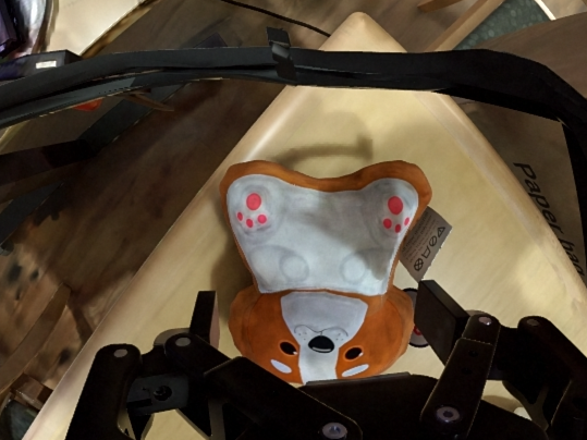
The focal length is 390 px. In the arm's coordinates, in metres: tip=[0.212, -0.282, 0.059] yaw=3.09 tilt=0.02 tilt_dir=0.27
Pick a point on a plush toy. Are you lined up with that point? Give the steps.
Plush toy: at (318, 230)
Spot straight below the gripper: (313, 290)
Error right in the picture ~ 0.003 m
Error up in the picture ~ 0.027 m
Picture right, in the arm's axes = (cos(yaw), sin(yaw)) = (cos(3.09), sin(3.09)) = (-0.999, 0.052)
Picture up, in the arm's axes = (-sin(yaw), cos(yaw)) = (-0.052, -0.999)
Move = error right * picture right + error up * picture up = 0.003 * (-0.999, 0.052) + 0.027 * (-0.052, -0.999) = (-0.004, -0.027) m
Target = tip + move = (0.212, -0.282) + (-0.004, -0.027) = (0.208, -0.309) m
Length of the move = sqrt((-0.004)**2 + (-0.027)**2) = 0.027 m
Lined up (within 0.02 m)? 0.027 >= 0.02, so no
